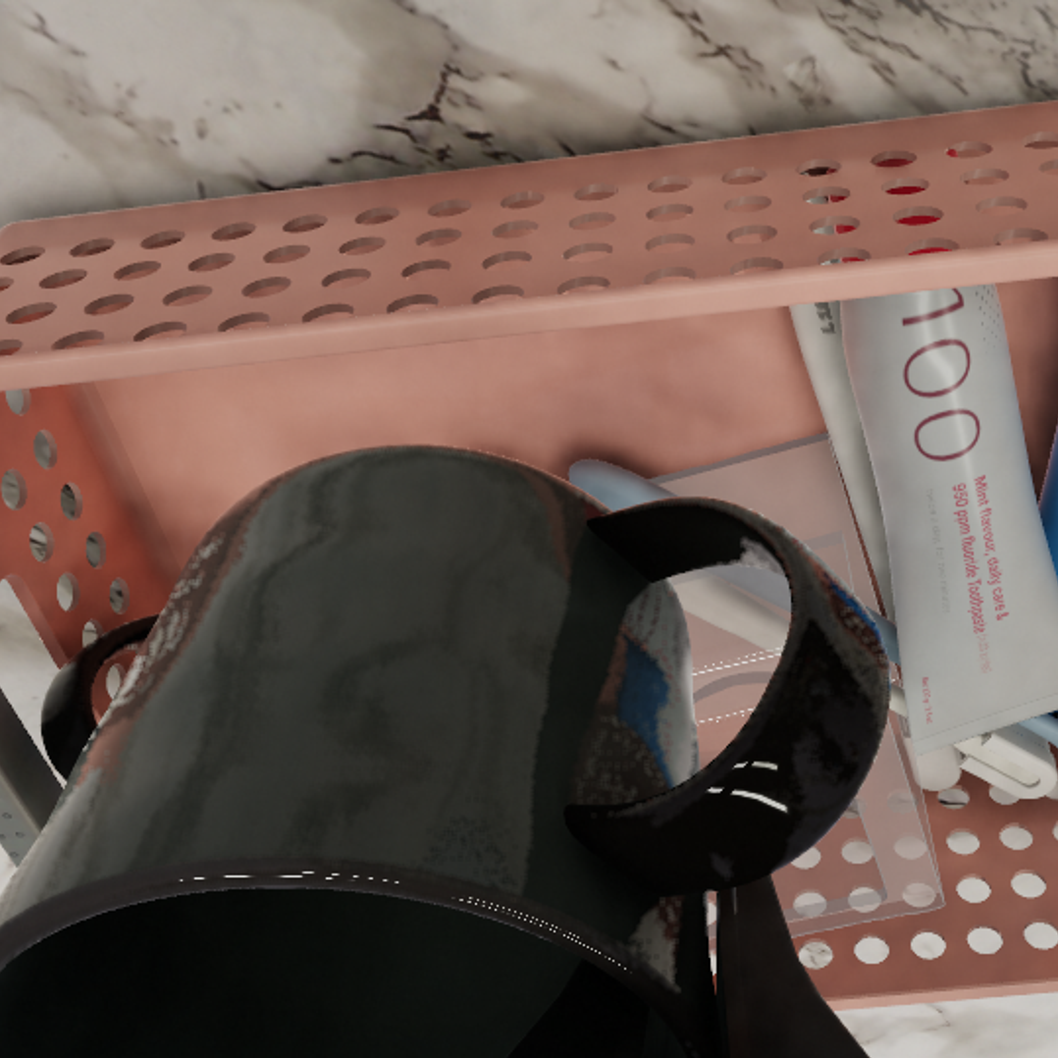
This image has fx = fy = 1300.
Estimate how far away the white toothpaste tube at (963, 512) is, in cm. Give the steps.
Actual span ≈ 3.6 cm
Opposite edges: (885, 526), (1036, 500)
Apparent span = √((1036 - 885)² + (526 - 500)²) = 153 px
Distance = focal length · actual span / apparent span = 1300 · 3.6 / 153 = 30.6 cm
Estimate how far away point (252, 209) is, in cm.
27.3
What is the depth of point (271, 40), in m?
0.265
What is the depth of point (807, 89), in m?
0.274
